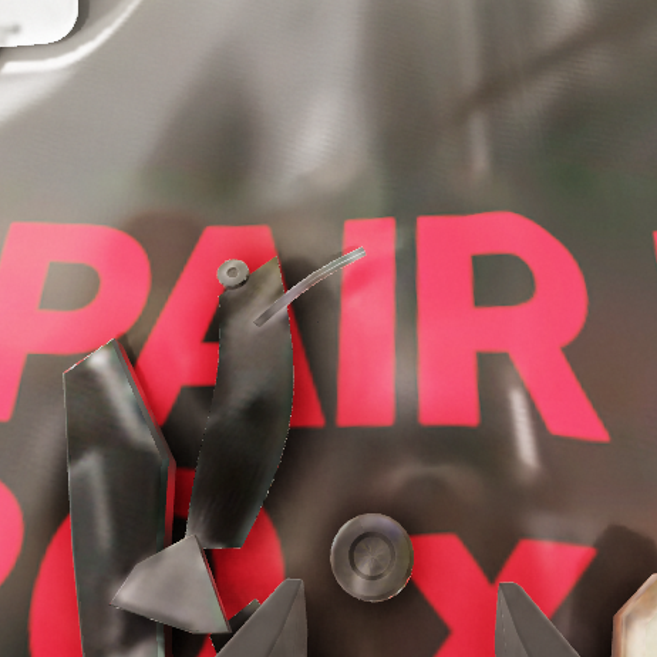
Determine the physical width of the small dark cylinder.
1.6 centimetres
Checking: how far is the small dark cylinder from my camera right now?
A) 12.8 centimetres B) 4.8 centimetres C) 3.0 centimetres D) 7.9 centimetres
A)
